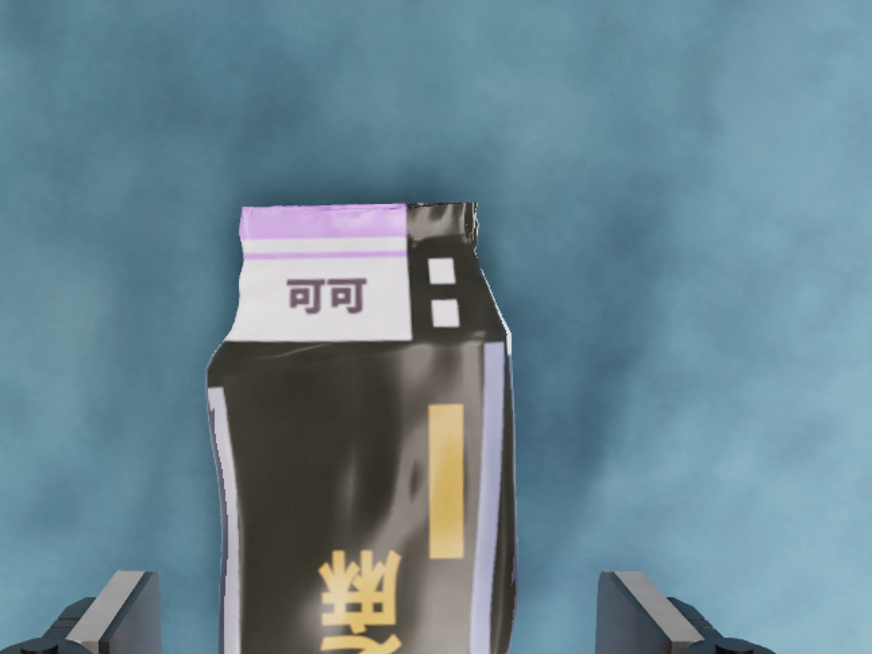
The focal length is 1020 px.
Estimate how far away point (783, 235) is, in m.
0.203
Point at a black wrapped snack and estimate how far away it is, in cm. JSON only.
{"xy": [344, 330], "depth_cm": 17.0}
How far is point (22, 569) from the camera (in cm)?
21.4
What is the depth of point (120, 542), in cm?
21.3
